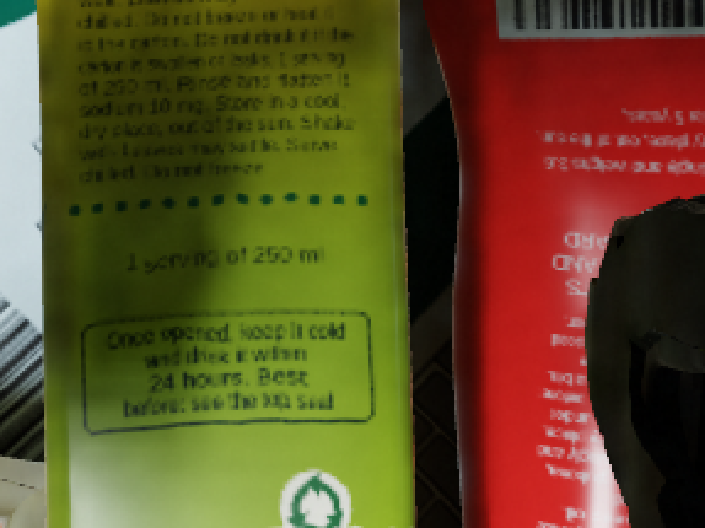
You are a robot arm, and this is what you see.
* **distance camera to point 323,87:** 11.4 centimeters
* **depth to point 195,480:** 11.2 centimeters
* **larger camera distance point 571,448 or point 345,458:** point 571,448
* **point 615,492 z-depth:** 13.8 centimeters
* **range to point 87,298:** 11.3 centimeters
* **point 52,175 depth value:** 11.4 centimeters
